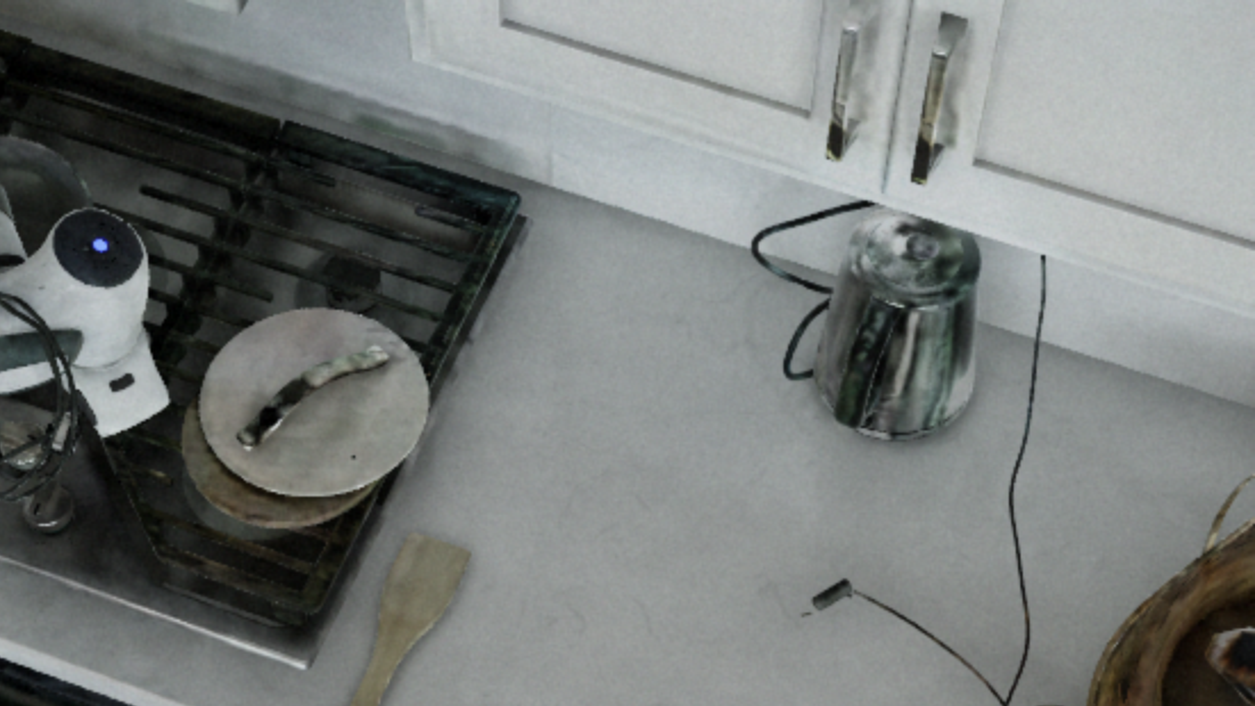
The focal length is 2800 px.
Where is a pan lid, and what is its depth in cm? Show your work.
Pixel: (310, 376)
Opposite edges: (201, 401), (428, 401)
Size in pixels = 428 − 201 = 227 px
True size ≈ 19.9 cm
Depth = focal length × true size ÷ size in pixels = 2800 × 19.9 ÷ 227 = 245.5 cm
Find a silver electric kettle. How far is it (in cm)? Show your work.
Pixel: (925, 322)
Opposite edges: (829, 306), (976, 350)
Size in pixels = √((976 − 829)² + (350 − 306)²) = 153 px
True size ≈ 13.7 cm
Depth = focal length × true size ÷ size in pixels = 2800 × 13.7 ÷ 153 = 250.7 cm
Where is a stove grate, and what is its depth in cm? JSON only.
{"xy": [310, 140], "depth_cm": 262.0}
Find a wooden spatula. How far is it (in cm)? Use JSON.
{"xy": [417, 561], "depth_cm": 244.1}
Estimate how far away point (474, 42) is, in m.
2.019
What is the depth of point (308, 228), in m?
2.653
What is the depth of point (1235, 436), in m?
2.499
